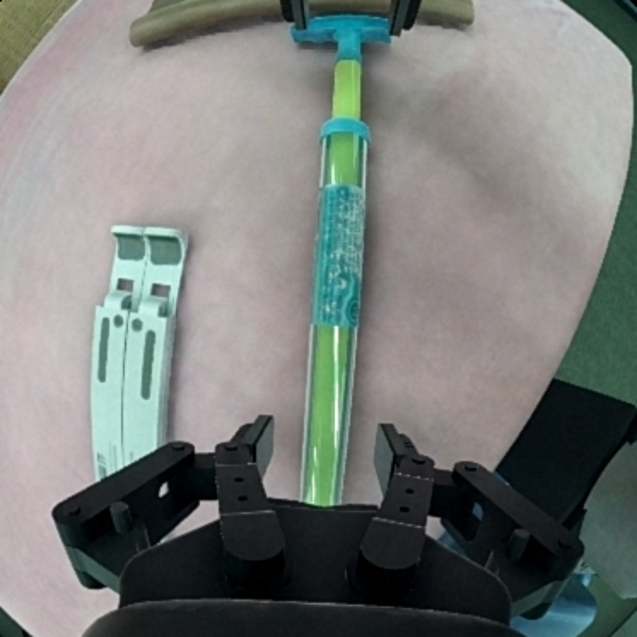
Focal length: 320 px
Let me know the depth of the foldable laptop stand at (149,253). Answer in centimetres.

19.5 cm.

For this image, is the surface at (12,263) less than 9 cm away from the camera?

No.

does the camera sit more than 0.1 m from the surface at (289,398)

Yes.

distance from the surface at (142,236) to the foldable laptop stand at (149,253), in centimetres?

1.3 cm.

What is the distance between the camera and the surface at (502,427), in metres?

0.195 m.

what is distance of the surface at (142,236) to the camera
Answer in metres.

0.188 m.

